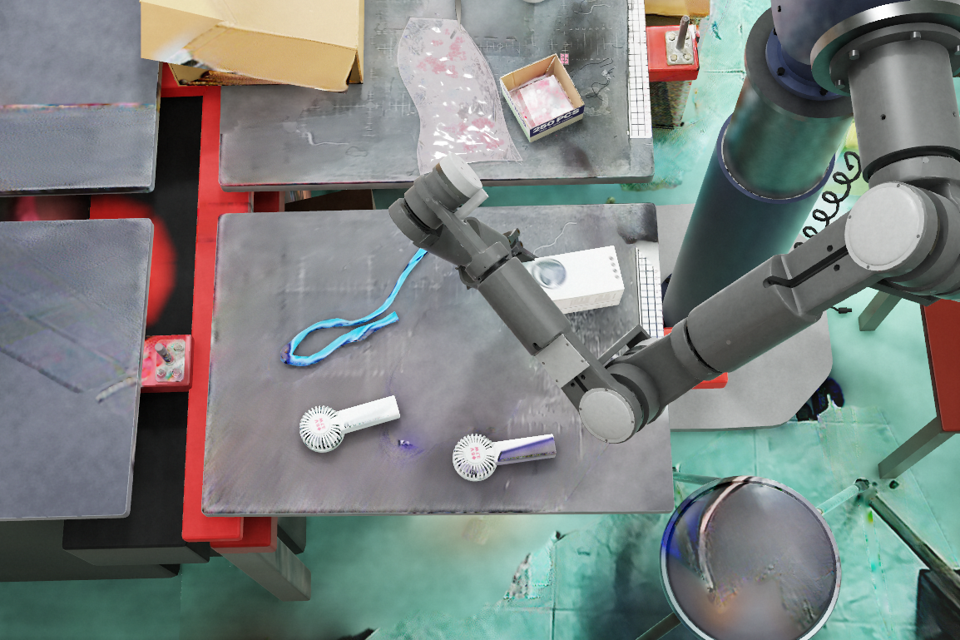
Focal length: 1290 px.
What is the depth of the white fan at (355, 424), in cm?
179.8
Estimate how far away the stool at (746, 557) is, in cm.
210.2
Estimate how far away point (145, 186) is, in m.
1.95
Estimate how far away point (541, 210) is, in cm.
190.2
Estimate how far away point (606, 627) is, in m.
2.51
